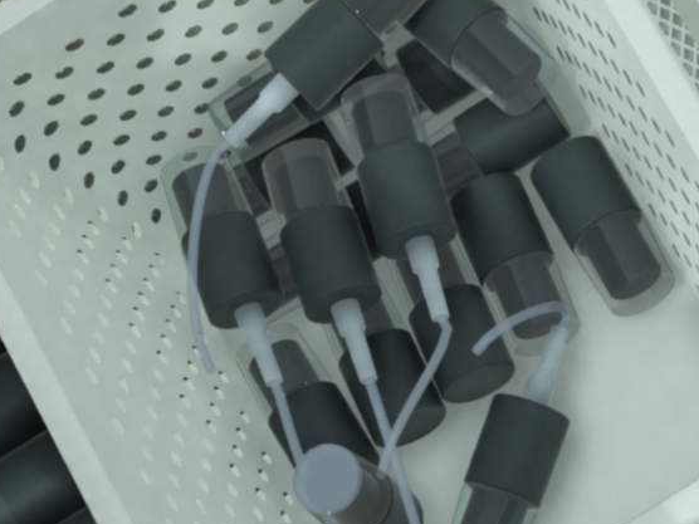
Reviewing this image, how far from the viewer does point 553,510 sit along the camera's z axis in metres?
1.400

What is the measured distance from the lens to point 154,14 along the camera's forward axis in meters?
1.404

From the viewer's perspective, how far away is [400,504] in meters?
1.394

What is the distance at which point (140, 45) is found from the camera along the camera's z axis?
1410 mm

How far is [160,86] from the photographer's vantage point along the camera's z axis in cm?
142.2

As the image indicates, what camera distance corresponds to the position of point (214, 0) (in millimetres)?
1408

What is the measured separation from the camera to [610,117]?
1.401 metres
